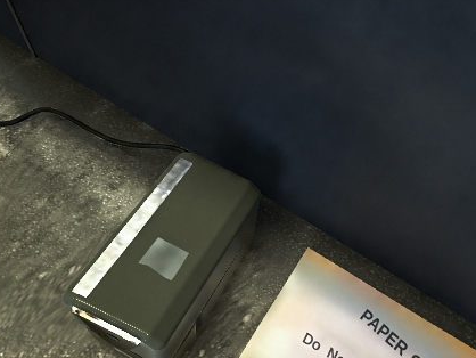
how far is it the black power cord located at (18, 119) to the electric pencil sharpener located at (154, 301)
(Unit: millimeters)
roughly 297 mm

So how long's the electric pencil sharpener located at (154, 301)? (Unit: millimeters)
roughly 157 mm

